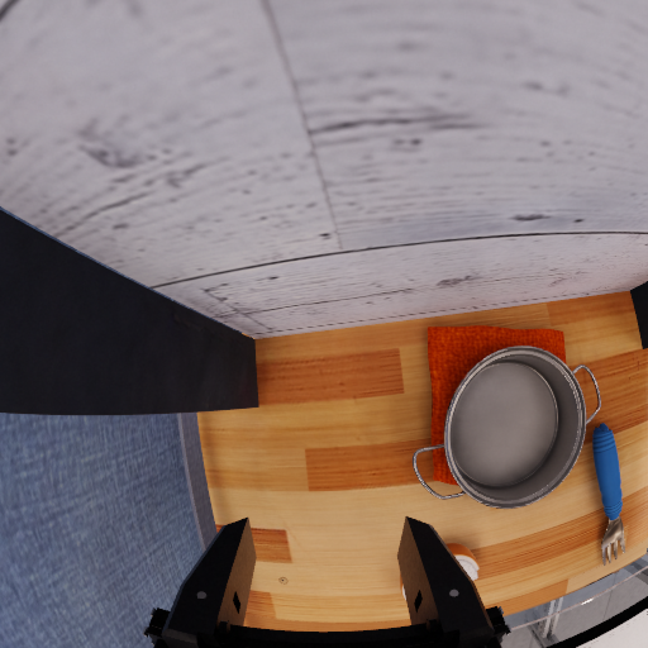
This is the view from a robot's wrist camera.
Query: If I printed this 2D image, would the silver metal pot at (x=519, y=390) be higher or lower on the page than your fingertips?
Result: Higher
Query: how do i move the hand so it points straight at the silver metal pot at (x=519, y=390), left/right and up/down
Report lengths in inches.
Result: Right 5.4 in and up 0.6 in
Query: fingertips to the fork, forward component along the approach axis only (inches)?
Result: 2.7 in
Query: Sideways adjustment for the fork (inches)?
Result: Right 8.3 in
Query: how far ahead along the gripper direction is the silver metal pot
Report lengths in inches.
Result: 4.0 in
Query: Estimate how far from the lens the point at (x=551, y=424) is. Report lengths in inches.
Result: 7.2 in
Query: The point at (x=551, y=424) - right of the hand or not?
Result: Yes
